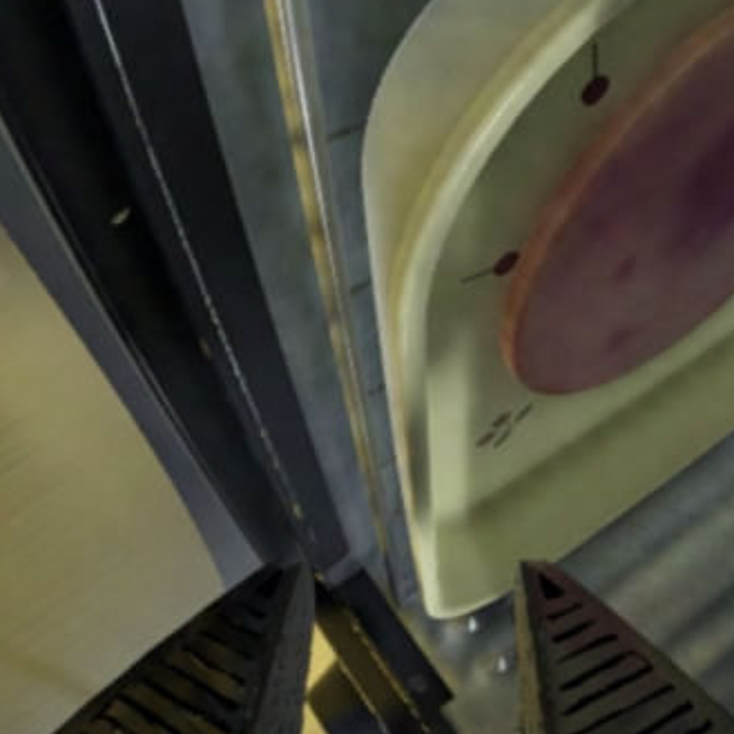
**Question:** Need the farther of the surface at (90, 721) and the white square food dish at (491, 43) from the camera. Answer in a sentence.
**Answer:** The surface at (90, 721), it's more distant.

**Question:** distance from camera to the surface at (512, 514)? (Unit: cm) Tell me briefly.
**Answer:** Around 17.8 cm.

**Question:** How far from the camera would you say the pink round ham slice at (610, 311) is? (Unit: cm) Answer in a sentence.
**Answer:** I'd say 12.8 cm.

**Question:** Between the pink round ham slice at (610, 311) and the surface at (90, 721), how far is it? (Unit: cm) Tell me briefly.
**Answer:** Around 10.0 cm.

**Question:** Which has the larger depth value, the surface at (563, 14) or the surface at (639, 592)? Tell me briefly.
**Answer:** the surface at (639, 592)

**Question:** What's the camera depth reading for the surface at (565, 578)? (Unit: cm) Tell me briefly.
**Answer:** Somewhere near 9.1 cm.

